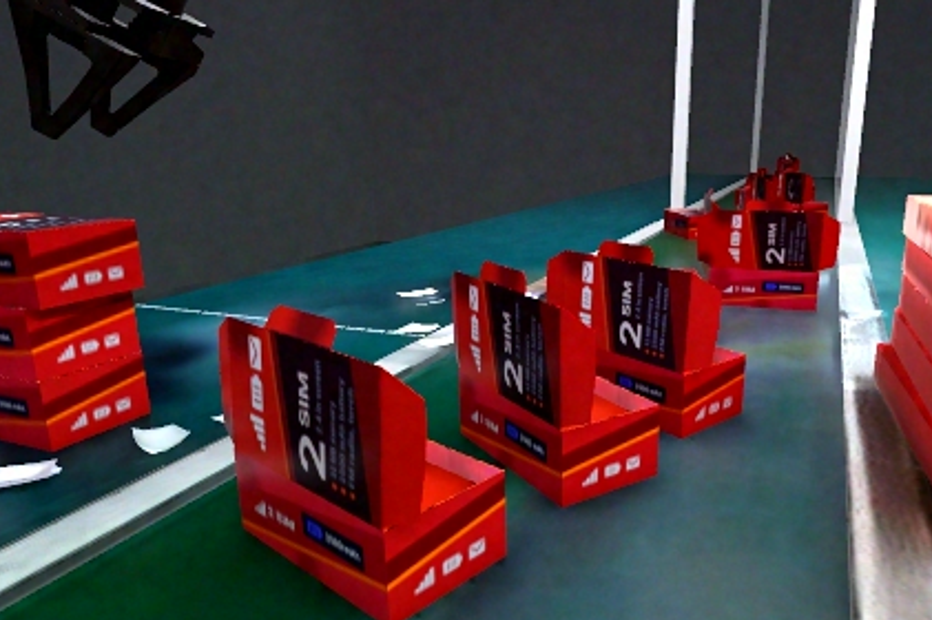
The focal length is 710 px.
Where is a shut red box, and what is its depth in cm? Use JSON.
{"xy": [25, 419], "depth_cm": 51.2}
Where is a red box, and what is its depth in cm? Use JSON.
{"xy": [375, 492], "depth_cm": 32.6}
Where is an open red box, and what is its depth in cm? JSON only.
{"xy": [749, 266], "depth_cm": 96.2}
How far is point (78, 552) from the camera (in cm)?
38.9
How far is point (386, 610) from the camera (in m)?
0.338
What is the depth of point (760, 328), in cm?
86.9
